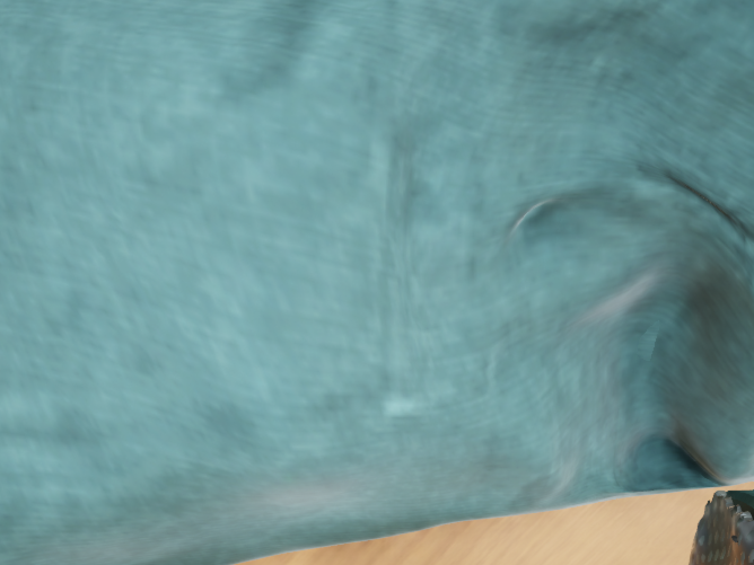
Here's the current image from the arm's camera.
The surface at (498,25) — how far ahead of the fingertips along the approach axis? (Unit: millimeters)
48 mm.
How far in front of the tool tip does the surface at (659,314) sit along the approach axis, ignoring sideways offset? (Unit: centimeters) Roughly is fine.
8 cm.
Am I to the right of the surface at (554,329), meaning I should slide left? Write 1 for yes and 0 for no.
0
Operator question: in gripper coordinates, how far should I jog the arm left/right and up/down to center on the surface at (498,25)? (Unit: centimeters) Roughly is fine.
Right 2 cm, up 4 cm.
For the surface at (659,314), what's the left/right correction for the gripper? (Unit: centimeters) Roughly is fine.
Right 6 cm.
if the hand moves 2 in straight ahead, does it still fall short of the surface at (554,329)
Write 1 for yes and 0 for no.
1
